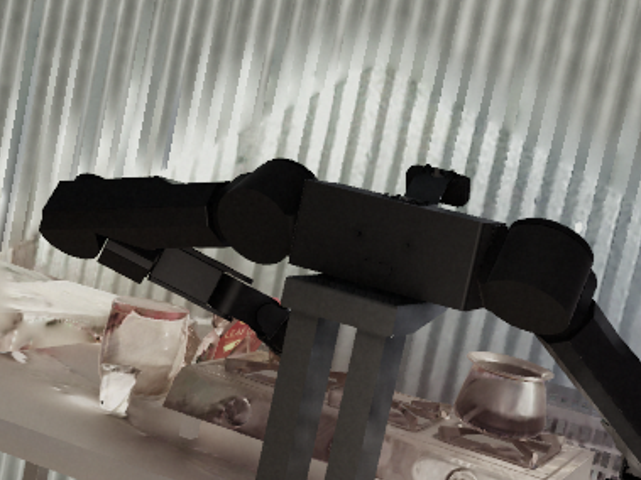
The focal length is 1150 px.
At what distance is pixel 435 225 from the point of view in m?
1.473

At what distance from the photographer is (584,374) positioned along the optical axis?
1.529 meters

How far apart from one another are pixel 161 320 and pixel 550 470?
2.991 ft

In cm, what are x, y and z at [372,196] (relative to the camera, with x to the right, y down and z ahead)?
(6.8, -5.6, 151.1)

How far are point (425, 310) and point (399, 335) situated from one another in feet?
0.252

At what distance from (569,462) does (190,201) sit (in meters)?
0.904

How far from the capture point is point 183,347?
2.542 meters

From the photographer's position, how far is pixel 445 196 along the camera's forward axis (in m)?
1.624

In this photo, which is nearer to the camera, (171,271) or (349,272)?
(349,272)

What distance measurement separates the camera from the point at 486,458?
2.015 m

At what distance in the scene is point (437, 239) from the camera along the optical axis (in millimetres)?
1472

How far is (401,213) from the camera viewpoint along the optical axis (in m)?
1.494

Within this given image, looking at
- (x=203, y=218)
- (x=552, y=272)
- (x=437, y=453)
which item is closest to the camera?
(x=552, y=272)

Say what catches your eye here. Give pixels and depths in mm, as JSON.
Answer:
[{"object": "small shiny cup", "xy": [112, 381], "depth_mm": 2341}, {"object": "steel pot", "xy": [504, 396], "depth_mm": 2058}]

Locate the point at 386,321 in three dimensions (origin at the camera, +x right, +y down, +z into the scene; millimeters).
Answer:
(80, 99, 1397)

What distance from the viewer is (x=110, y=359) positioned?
249.5 cm

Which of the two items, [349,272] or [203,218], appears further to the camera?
[203,218]

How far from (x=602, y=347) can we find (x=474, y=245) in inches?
9.20
